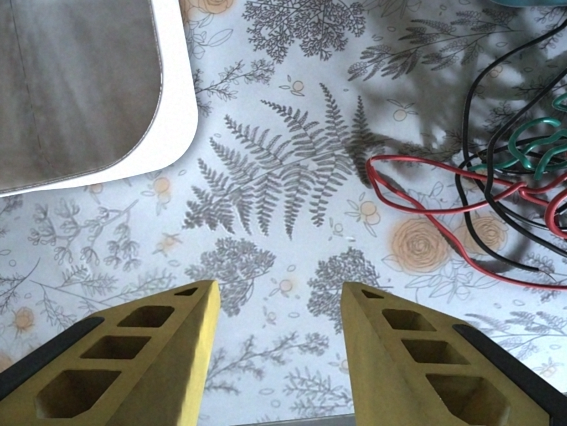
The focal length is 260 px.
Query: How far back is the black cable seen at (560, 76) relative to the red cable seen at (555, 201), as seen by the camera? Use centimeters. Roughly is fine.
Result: around 4 cm
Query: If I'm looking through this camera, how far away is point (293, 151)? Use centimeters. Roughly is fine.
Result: around 19 cm
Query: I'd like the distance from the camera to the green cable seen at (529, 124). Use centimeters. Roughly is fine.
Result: around 15 cm
